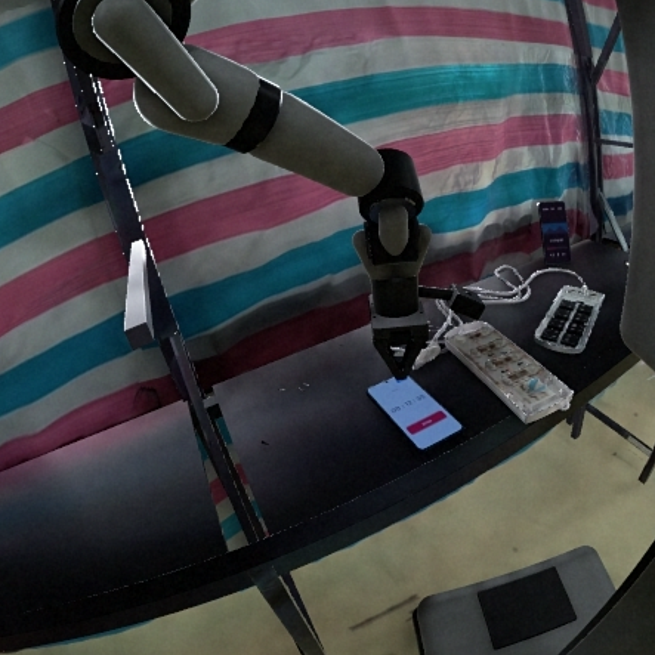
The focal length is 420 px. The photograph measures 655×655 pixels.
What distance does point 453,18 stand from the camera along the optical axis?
636 mm

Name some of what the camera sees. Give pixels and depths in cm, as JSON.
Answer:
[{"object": "white power strip housing", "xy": [533, 391], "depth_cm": 54.9}, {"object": "socket plate", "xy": [564, 312], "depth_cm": 71.7}, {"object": "white power cable", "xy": [494, 302], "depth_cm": 80.0}]

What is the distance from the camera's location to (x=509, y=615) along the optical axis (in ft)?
2.223

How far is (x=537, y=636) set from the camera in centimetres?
62.1

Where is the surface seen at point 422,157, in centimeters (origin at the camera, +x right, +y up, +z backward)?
(18.1, 31.9, -72.6)

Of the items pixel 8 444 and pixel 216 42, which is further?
pixel 8 444

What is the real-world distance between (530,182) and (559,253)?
7.32 inches

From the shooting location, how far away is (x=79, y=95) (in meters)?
0.459

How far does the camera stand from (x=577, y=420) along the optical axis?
127.6cm

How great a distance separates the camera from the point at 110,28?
0.170 metres

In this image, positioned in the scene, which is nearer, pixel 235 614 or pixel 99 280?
pixel 99 280

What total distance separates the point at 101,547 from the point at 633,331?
633 millimetres

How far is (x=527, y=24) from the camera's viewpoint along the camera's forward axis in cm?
71.7

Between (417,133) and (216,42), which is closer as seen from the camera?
(216,42)

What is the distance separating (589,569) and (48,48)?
144.3 centimetres

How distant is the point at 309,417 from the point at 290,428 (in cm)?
3.4

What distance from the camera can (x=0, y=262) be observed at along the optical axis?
1.652 ft

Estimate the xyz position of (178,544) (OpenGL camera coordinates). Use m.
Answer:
(-0.180, -0.266, -0.436)
